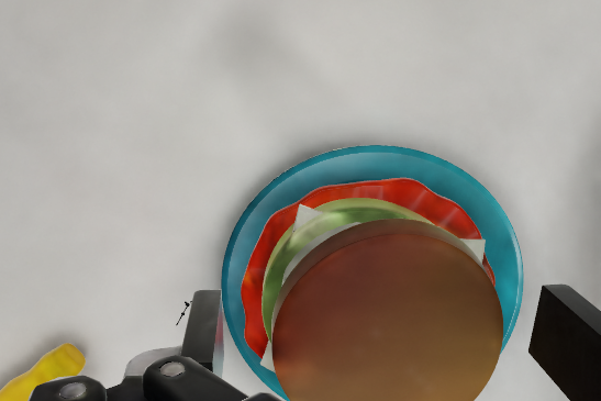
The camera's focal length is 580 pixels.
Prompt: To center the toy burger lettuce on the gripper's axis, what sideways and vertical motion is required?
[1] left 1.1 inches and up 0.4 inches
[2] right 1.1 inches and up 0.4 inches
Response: 1

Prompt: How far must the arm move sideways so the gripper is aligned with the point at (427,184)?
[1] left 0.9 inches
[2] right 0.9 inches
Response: 2

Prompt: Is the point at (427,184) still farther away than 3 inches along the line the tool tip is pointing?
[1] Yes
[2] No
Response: 2

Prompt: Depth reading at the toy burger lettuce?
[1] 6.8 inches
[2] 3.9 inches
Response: 1

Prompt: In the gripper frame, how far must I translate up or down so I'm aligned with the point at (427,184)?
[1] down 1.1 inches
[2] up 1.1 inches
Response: 2

